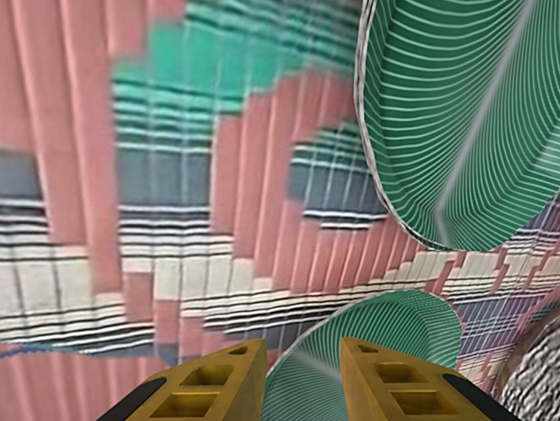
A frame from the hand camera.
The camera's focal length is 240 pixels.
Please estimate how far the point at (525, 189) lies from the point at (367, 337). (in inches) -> 10.2 inches.
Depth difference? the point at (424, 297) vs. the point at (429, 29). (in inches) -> 2.2 inches.
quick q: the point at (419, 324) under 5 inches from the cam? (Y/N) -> N.
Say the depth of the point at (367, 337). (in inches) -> 10.5 inches.
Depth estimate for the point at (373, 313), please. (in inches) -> 10.3 inches.
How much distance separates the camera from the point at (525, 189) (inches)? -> 10.4 inches.
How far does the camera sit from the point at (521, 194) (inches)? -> 10.3 inches.
